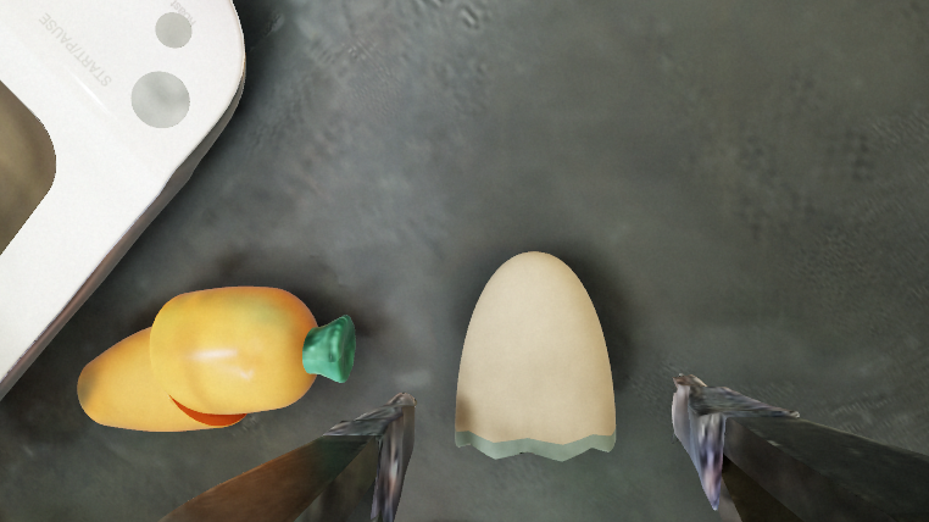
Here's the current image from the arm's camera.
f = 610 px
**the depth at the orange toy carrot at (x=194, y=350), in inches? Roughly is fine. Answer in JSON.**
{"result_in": 6}

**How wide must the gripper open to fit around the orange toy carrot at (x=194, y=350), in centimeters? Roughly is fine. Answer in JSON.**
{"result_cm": 4}

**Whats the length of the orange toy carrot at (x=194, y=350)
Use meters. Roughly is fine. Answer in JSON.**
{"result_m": 0.05}

